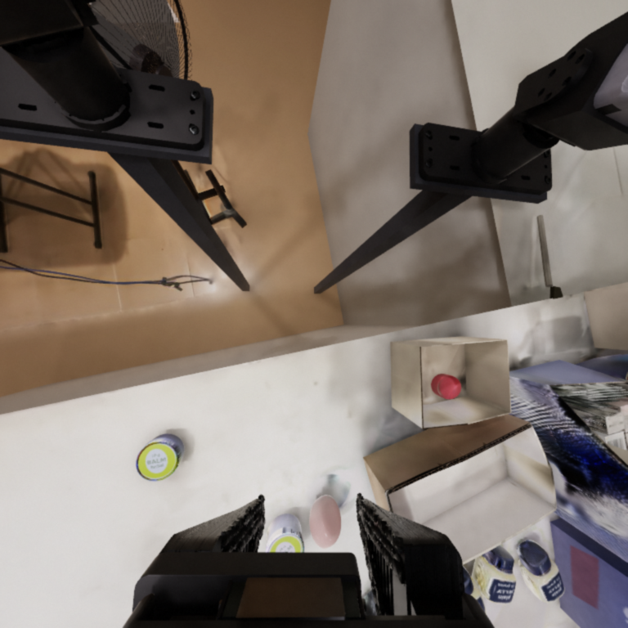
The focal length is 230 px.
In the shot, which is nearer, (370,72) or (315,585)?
(315,585)

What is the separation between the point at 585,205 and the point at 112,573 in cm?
90.4

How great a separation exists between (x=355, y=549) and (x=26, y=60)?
0.550m

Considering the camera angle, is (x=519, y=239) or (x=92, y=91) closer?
(x=92, y=91)

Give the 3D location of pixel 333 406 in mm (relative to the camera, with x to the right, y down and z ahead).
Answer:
(23, 113, 280)

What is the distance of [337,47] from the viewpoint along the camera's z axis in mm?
954

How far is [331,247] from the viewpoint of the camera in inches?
60.36

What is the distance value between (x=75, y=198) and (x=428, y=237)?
1713 mm

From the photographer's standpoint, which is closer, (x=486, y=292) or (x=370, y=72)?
(x=486, y=292)

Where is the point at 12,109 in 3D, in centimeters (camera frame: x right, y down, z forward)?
(-28.4, -19.3, 21.7)

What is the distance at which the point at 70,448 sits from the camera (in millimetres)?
232

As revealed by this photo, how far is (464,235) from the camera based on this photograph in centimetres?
53.0

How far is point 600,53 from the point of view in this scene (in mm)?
176

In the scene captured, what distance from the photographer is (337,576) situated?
72mm

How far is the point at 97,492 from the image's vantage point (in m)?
0.235

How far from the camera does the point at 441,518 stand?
0.946 feet

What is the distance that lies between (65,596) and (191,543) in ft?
1.030
